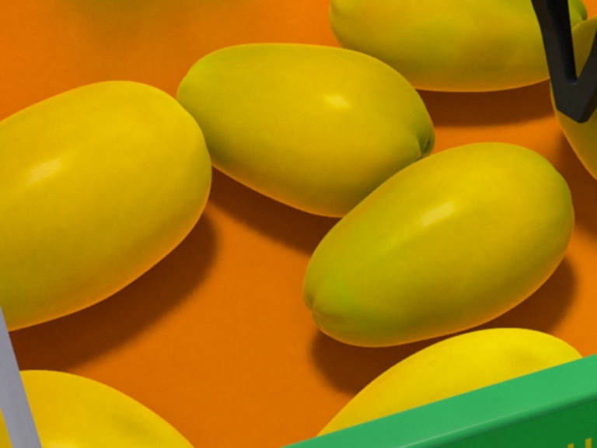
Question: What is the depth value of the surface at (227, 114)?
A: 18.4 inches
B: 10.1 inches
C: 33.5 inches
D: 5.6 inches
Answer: C

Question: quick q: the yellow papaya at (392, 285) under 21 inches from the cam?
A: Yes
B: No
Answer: B

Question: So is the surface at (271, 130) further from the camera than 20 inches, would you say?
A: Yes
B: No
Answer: A

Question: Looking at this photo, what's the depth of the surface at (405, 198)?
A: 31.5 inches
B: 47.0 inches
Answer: A

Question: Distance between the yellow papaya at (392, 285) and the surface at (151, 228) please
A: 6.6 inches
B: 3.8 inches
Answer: B

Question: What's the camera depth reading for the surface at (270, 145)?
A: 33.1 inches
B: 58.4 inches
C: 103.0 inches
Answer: A

